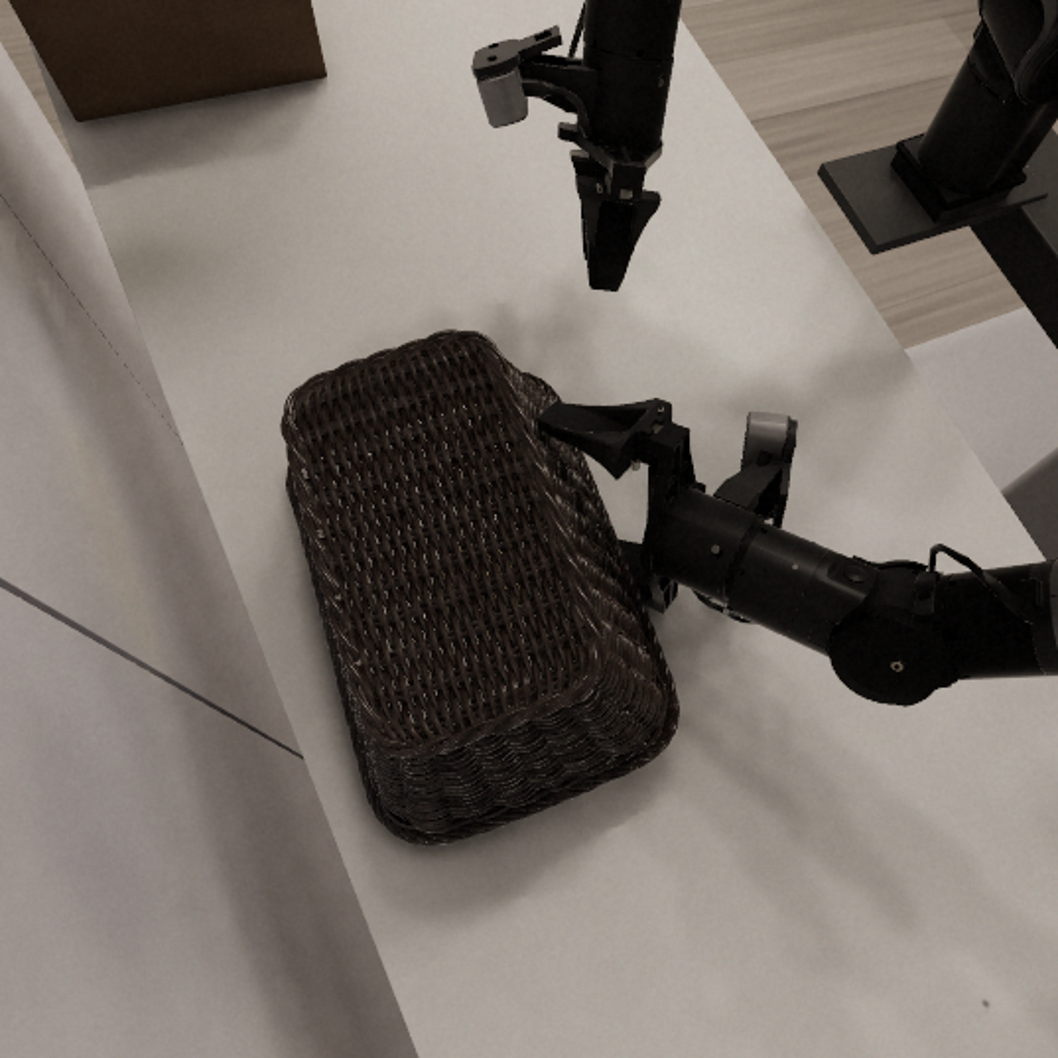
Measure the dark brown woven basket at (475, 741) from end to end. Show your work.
Real span ≈ 28.4 cm
Opposite edges: (390, 349), (543, 809)
Span in pixels = √((543 - 390)² + (809 - 349)²) = 485 px
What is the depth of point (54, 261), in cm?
69.4
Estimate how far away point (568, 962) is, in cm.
46.8
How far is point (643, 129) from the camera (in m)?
0.490
